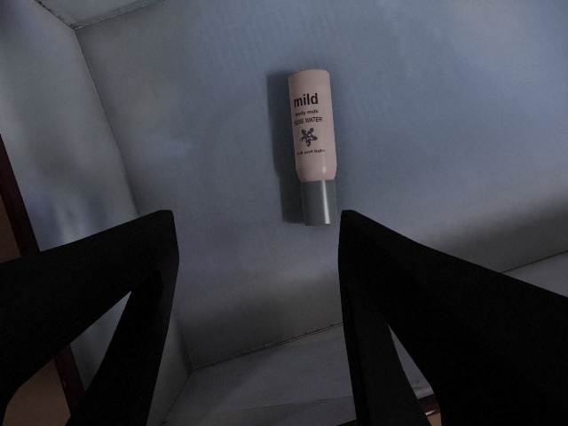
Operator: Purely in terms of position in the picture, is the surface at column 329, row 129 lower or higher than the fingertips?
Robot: The surface at column 329, row 129 is higher in the picture.
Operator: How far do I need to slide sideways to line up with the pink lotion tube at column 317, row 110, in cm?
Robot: It comes to 2.1 cm right.
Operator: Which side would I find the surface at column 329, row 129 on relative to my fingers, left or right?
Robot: Right, that's it.
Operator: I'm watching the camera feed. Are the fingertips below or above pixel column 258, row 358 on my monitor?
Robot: The fingertips appear above pixel column 258, row 358 in the camera image.
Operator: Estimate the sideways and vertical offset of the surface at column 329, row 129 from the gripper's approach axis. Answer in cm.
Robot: Move 2.7 cm right and 1.6 cm down.
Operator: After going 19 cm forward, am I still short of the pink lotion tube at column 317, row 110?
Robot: No
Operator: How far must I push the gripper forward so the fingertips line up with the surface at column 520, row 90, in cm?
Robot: 13.7 cm ahead.
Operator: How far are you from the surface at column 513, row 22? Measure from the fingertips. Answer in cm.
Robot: Approximately 19.6 cm.
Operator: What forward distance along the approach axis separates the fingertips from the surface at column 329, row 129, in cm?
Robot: I'd say 11.2 cm.
